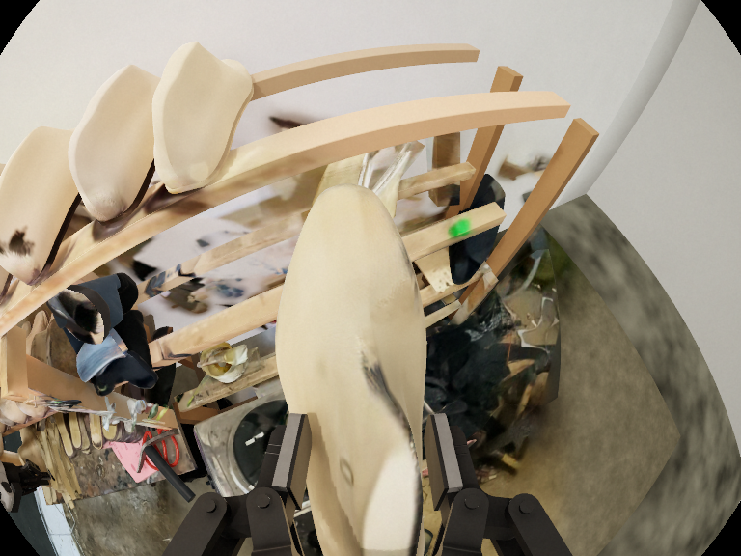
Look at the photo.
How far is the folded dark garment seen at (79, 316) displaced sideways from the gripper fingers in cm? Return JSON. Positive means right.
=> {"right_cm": -36.6}
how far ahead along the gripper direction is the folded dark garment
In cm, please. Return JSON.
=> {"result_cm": 12.7}
